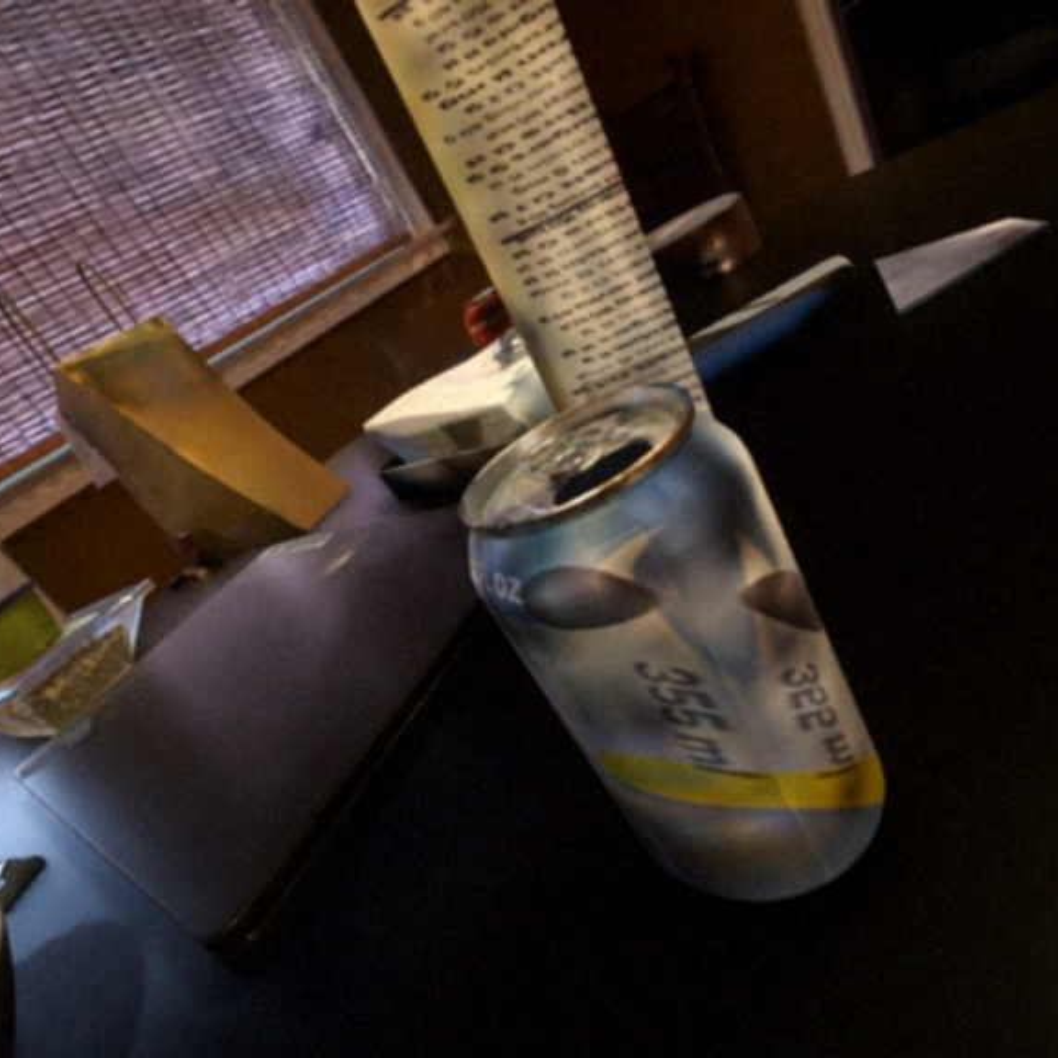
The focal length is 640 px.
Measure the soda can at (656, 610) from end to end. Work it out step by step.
True size ≈ 12.4 cm
Edge pixels: (559, 415), (799, 894)
Size in the image = √((799 − 559)² + (894 − 415)²) = 536 px
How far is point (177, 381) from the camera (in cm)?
67.4
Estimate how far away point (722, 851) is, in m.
0.14
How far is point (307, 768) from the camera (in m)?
0.27
